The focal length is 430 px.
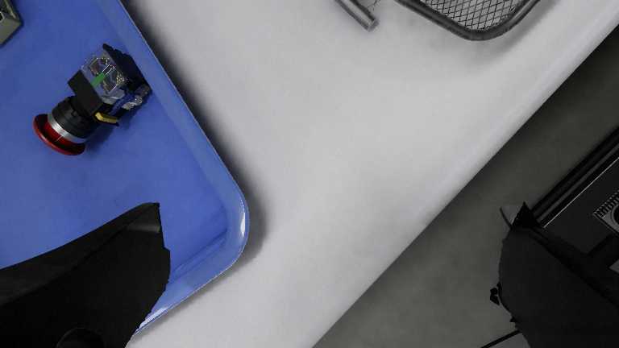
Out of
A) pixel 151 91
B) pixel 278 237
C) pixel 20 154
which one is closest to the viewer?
pixel 278 237

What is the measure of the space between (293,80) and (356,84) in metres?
0.042

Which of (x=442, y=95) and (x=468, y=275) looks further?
(x=468, y=275)

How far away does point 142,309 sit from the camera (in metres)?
0.108

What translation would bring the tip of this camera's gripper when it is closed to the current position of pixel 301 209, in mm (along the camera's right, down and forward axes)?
(-12, 4, 150)

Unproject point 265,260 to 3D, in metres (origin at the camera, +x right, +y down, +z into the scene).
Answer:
(-0.029, 0.057, 0.283)

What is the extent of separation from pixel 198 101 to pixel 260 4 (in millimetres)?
78

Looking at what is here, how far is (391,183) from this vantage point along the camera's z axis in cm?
25.9

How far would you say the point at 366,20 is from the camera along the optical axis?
0.254 m

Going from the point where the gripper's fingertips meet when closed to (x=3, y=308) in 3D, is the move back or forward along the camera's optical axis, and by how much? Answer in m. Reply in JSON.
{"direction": "back", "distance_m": 0.062}

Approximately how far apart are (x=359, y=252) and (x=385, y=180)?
4.8 centimetres

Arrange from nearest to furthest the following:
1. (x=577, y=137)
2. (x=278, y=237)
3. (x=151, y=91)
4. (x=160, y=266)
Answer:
(x=160, y=266) → (x=278, y=237) → (x=151, y=91) → (x=577, y=137)

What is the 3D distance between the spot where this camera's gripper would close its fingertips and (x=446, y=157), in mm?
148

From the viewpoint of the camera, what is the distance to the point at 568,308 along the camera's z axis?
8.7 centimetres

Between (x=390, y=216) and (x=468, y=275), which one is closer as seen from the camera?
(x=390, y=216)

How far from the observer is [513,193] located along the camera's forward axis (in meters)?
0.930

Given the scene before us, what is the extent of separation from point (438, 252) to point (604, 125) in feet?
1.412

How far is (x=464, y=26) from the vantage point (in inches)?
7.79

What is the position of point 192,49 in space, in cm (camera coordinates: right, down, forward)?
(-8.2, -8.7, 29.9)

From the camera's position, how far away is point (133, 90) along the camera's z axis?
28.9cm

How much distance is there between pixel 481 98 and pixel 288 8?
5.28 inches

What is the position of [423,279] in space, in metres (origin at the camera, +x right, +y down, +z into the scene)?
(0.262, 0.242, 0.983)

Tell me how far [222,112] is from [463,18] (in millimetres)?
163

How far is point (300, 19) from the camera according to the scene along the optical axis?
276 millimetres

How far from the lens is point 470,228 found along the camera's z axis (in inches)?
37.58

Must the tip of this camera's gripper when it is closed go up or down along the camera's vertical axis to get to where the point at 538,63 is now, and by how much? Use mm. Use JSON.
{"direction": "up", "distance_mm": 81}
